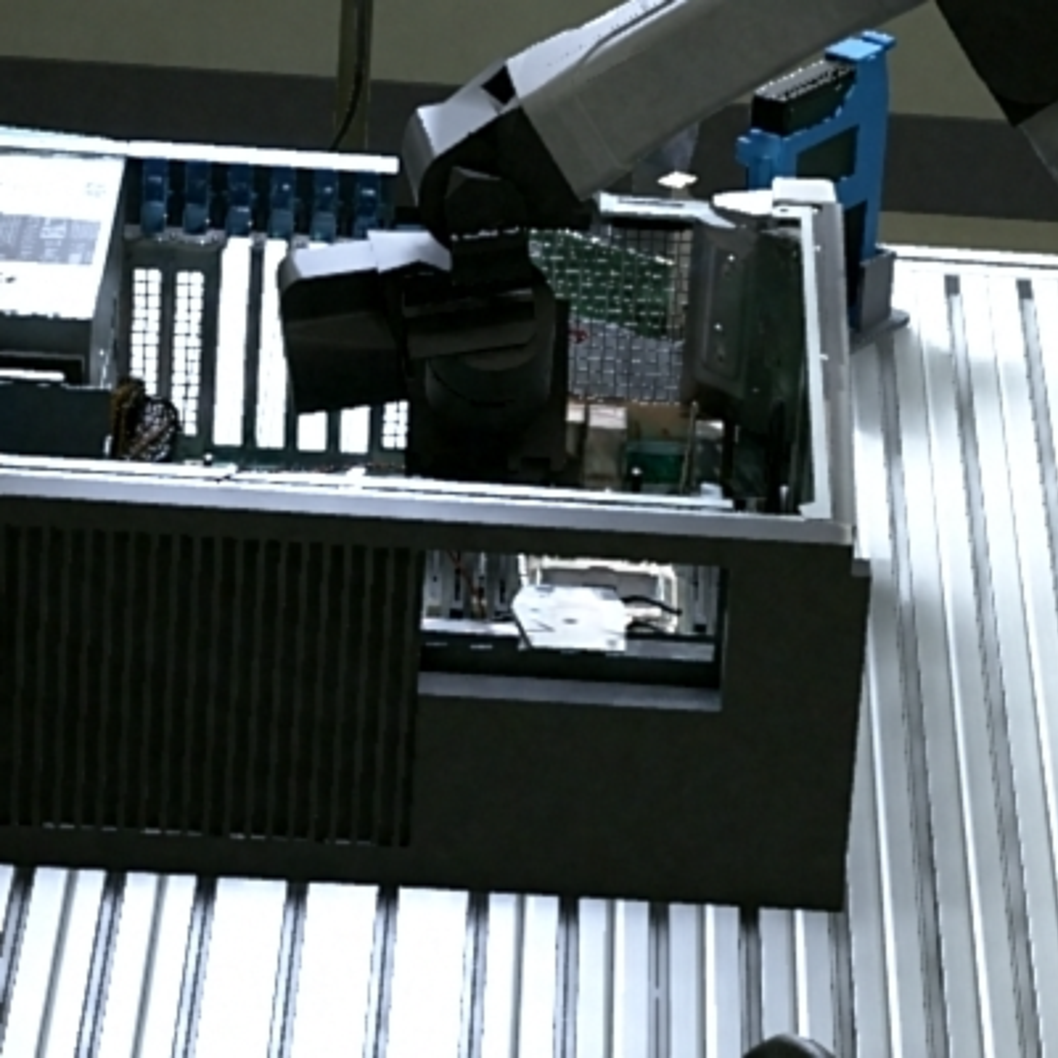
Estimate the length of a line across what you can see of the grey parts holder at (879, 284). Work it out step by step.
Actual size ≈ 5.1 cm
Opposite edges: (875, 343), (893, 249)
Size in pixels = √((893 - 875)² + (343 - 249)²) = 96 px
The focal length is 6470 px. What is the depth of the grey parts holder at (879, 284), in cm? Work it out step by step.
Depth = focal length · actual size / size in pixels = 6470 · 5.1 / 96 = 343.7 cm
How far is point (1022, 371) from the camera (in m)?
3.387
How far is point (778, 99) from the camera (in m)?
3.286
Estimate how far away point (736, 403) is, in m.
3.128
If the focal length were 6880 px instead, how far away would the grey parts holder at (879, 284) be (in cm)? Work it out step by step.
Depth = focal length · actual size / size in pixels = 6880 · 5.1 / 96 = 365.5 cm
